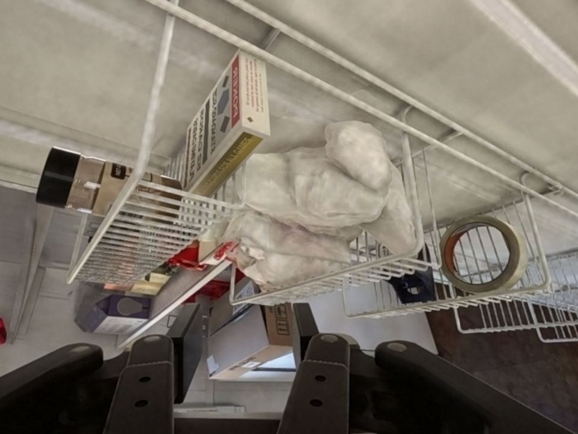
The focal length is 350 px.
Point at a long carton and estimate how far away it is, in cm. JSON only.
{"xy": [206, 170], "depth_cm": 21.6}
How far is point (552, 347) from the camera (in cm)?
121.6
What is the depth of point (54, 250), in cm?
135.9
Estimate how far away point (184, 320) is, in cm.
12.9
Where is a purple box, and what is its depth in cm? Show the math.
Location: (104, 315)
Opposite edges: (87, 312), (148, 316)
Size in pixels = sqrt((148 - 87)**2 + (316 - 312)**2) = 61 px
True size ~ 20.9 cm
Distance = focal length * true size / size in pixels = 350 * 20.9 / 61 = 119.9 cm
